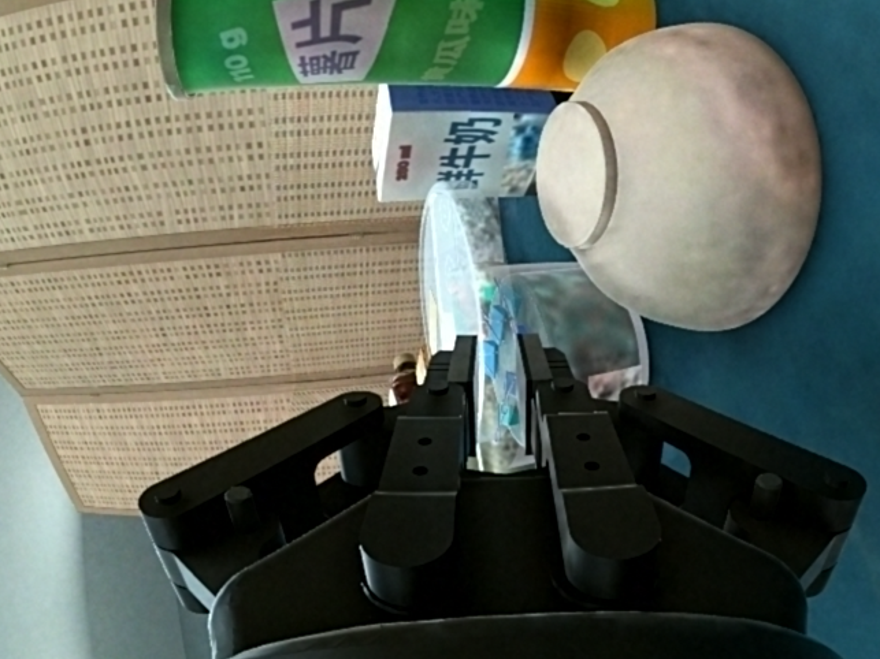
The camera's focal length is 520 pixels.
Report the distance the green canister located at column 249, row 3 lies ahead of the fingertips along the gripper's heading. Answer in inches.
0.8 in
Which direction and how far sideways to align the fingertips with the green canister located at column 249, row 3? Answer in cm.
left: 8.4 cm
